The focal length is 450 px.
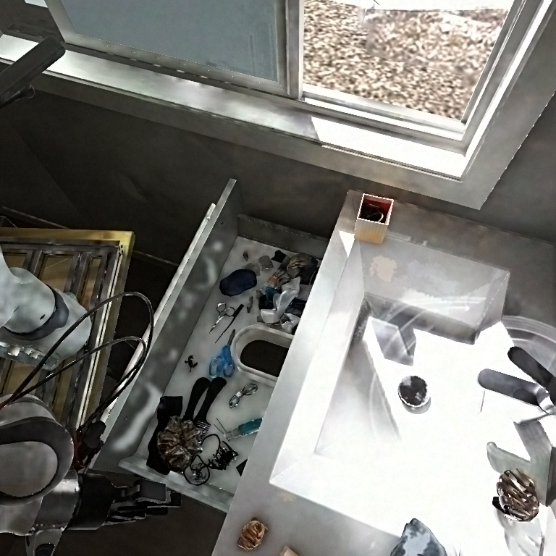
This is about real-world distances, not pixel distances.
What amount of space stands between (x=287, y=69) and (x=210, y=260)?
49.4cm

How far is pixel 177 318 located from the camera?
1.07m

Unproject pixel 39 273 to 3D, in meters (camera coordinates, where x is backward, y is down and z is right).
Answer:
(-1.148, -0.012, -0.607)

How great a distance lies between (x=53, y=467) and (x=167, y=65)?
0.87 meters

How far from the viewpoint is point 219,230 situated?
1163 mm

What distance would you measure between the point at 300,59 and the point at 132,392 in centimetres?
76.8

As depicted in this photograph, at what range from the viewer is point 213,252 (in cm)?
116.5

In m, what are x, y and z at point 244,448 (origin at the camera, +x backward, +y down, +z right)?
(-1.059, 0.400, -0.079)

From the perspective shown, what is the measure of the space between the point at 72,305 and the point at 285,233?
1.857 feet

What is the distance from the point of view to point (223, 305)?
1.22m

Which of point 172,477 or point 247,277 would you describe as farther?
point 247,277

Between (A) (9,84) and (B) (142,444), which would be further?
(B) (142,444)

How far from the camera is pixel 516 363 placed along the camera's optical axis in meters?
0.70

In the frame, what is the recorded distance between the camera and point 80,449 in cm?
68.2

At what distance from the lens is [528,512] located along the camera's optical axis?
69.1 centimetres

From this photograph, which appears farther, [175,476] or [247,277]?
[247,277]

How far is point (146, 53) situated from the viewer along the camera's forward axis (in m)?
1.03
